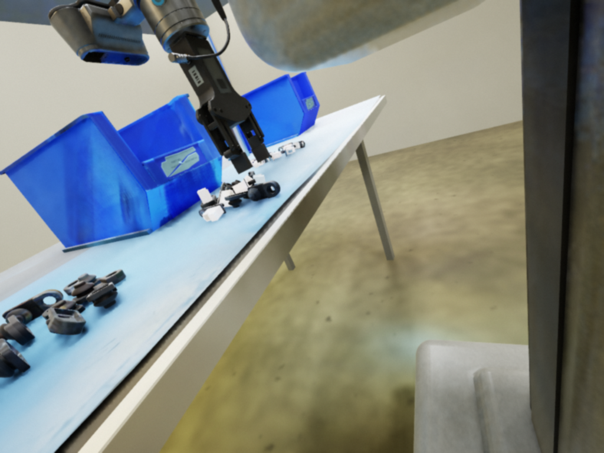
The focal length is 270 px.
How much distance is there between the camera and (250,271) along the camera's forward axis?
0.699ft

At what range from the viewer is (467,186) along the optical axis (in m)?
1.90

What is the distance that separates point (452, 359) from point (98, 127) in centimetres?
79.5

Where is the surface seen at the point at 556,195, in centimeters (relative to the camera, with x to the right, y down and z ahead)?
(19.1, -2.3, 20.2)

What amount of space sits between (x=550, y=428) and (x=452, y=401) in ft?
0.78

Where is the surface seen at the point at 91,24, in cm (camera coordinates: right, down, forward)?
(-21.5, -20.7, 27.6)

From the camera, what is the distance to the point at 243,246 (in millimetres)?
255

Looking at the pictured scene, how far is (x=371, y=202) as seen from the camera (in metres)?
1.36

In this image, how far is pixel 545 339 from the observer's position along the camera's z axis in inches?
11.45

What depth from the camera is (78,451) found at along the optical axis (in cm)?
12.0

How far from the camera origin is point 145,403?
0.13m

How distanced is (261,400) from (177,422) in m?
1.06

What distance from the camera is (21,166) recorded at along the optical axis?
0.47 m

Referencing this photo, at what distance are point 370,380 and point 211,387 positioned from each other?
0.70 metres

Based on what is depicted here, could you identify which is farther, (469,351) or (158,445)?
(469,351)

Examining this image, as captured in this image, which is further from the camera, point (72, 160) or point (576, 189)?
point (72, 160)

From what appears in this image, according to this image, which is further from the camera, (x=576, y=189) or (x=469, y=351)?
(x=469, y=351)
